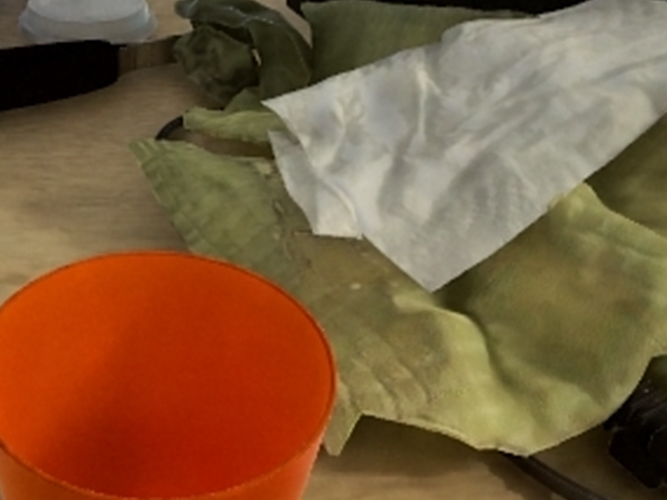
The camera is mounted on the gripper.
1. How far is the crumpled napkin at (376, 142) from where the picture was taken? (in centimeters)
around 30.4 cm
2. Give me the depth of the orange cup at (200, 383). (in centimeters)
around 21.8 cm
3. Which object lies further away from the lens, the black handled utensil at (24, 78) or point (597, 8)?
the black handled utensil at (24, 78)
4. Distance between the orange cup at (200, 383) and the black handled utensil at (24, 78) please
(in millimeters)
around 273 mm
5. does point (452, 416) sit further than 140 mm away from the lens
yep
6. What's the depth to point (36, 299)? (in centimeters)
around 18.5 cm
